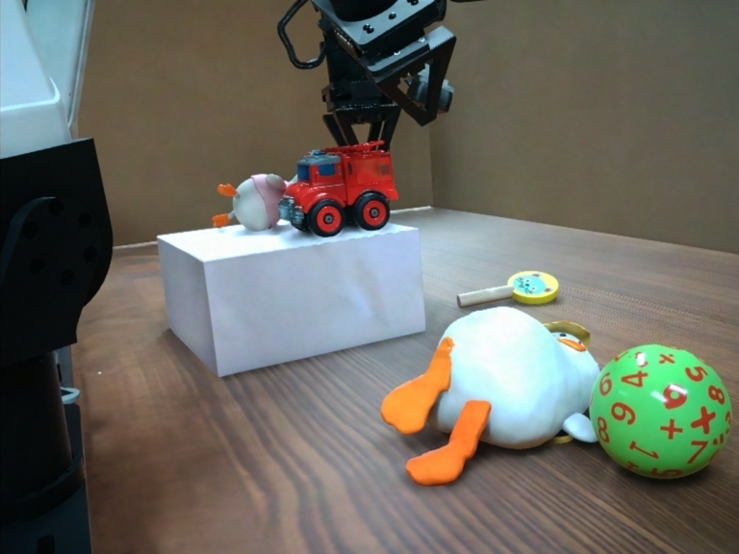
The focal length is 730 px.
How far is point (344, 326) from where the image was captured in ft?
1.989

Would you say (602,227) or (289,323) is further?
(602,227)

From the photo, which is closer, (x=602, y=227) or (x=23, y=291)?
(x=23, y=291)

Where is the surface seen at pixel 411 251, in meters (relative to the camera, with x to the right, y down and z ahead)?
(0.036, -0.022, 0.625)

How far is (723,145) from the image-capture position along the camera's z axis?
0.856 m

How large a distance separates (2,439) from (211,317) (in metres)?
0.284

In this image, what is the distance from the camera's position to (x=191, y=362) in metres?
0.611

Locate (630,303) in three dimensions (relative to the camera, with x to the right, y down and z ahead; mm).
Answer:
(246, 25, 684)

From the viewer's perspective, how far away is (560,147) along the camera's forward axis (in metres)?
1.134

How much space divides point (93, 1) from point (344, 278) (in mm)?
388

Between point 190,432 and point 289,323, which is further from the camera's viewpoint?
point 289,323

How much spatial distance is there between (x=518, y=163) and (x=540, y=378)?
0.912m

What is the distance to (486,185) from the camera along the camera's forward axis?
1.345 m

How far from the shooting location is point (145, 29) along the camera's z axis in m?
1.261

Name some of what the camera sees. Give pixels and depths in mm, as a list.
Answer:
- white duck toy [504, 381]: 376 mm
- red toy fire truck [305, 204]: 606 mm
- green ball [686, 399]: 332 mm

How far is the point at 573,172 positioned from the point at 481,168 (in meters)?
0.264

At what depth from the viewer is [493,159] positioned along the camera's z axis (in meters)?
1.312

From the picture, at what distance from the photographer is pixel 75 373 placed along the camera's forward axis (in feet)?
1.982
